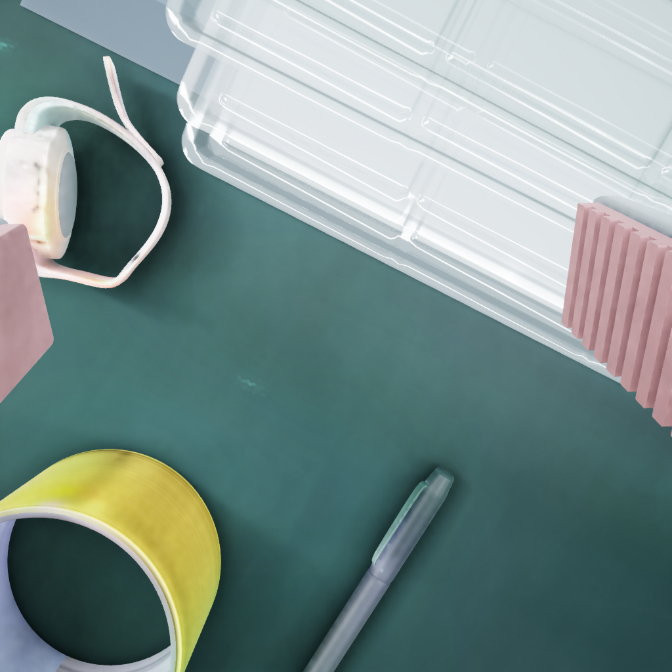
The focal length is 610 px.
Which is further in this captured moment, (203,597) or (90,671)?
(90,671)

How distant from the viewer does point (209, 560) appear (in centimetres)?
21.2

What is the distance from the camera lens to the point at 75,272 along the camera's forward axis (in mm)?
194

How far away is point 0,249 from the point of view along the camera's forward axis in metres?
0.081

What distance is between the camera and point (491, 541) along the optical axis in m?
0.223

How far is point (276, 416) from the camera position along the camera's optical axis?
22.0 centimetres

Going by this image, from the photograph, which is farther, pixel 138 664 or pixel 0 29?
pixel 138 664

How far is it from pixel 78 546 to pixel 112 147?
14.8 cm

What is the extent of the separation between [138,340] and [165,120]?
77 millimetres

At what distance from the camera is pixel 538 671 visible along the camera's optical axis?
230 mm

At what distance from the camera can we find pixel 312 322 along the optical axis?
0.705ft

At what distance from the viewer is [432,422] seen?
0.715 feet

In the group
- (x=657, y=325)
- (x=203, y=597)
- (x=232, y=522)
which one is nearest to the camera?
(x=657, y=325)

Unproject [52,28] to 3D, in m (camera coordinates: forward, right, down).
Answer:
(0.204, -0.096, -0.104)

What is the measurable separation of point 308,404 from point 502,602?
104mm

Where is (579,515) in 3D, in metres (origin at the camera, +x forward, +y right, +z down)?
(0.221, 0.089, 0.065)

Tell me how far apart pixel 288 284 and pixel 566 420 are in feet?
0.361
